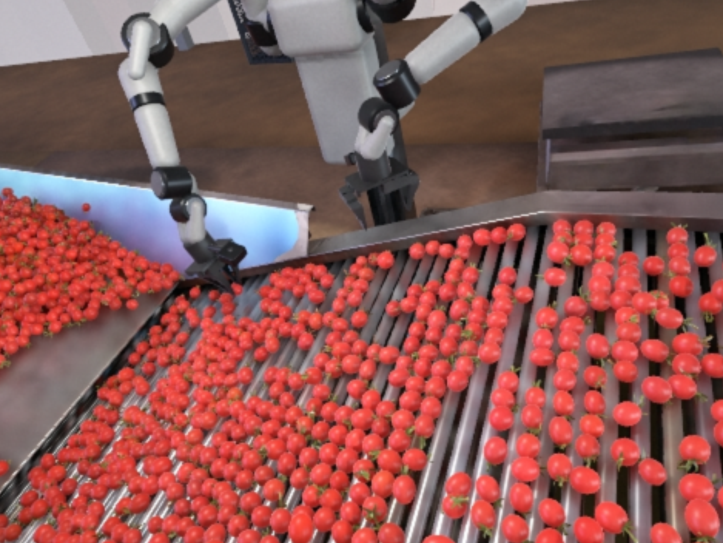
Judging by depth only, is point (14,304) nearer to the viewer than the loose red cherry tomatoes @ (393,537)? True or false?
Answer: False
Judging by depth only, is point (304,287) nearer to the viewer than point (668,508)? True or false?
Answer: False
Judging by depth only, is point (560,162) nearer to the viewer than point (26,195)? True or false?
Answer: False
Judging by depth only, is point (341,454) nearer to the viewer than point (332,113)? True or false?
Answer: True
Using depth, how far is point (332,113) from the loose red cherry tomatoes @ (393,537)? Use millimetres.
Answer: About 937 mm
